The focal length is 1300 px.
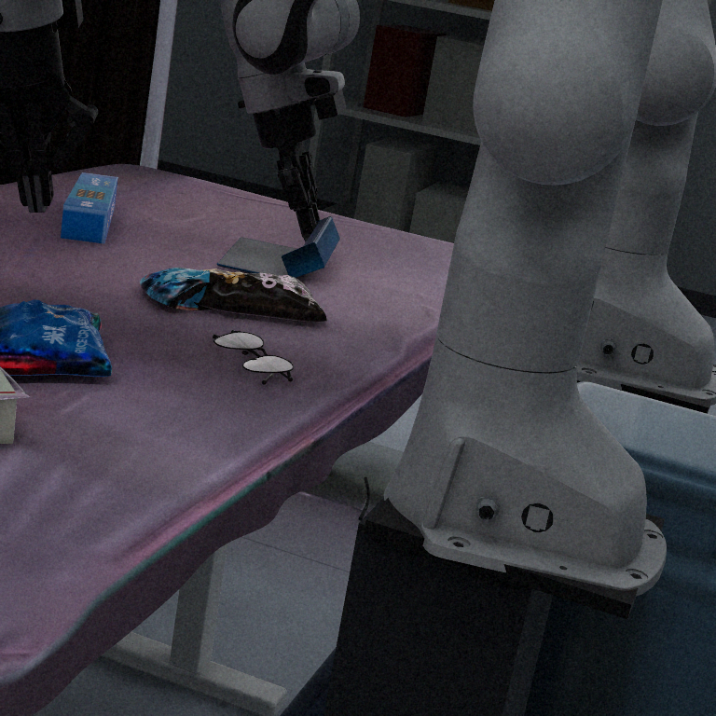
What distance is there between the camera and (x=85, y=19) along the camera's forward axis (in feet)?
7.325

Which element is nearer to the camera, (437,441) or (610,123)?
(610,123)

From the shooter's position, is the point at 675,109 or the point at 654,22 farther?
the point at 675,109

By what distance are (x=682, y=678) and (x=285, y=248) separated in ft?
2.708

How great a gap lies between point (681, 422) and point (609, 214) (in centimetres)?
35.0

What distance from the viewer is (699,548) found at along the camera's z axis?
1.126 m

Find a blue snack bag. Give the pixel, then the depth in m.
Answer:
(42, 346), 1.155 m

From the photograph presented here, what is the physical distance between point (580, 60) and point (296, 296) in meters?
0.669

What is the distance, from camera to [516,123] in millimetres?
816

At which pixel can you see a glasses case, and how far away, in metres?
(250, 257), 1.655 metres

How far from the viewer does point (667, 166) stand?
4.546 feet

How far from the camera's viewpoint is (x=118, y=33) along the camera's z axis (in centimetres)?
227.5

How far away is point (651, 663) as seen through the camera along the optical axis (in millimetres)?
1147

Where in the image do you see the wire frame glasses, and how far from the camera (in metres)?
[262,365], 1.260 metres

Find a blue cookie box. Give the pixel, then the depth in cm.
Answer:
[94,217], 160.3 cm

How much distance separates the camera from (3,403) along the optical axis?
1004mm

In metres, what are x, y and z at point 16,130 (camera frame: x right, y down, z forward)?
(-0.296, -0.197, 1.121)

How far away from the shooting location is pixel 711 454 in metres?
1.173

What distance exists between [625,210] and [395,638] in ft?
1.917

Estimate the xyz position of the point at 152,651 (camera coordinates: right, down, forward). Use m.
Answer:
(-0.327, 0.466, 2.059)
